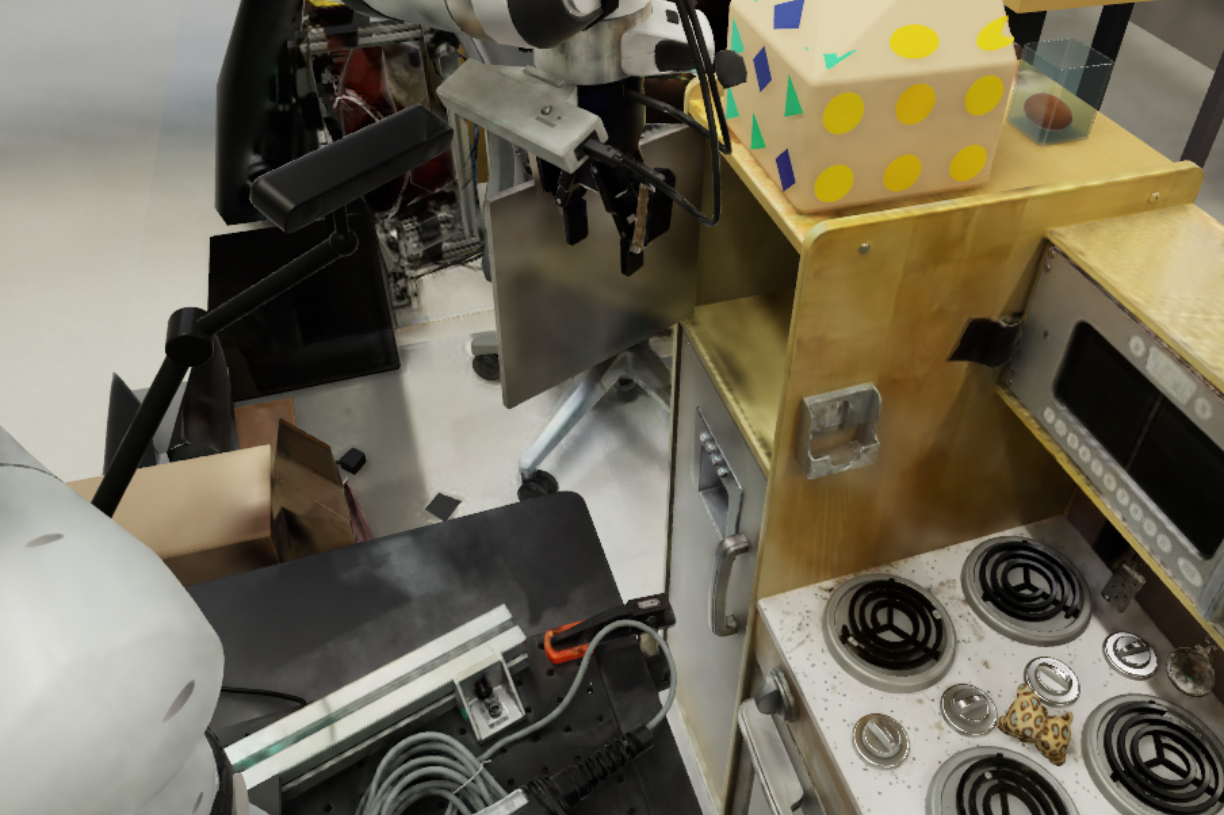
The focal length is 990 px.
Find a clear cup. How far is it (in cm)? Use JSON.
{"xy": [1059, 96], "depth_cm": 87.8}
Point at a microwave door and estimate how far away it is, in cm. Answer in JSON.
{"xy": [1190, 505], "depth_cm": 75.3}
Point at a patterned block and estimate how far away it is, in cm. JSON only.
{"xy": [933, 57], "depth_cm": 75.4}
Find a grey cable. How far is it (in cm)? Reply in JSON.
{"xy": [383, 802], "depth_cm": 68.0}
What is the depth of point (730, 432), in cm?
103.5
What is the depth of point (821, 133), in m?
0.75
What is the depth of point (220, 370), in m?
1.98
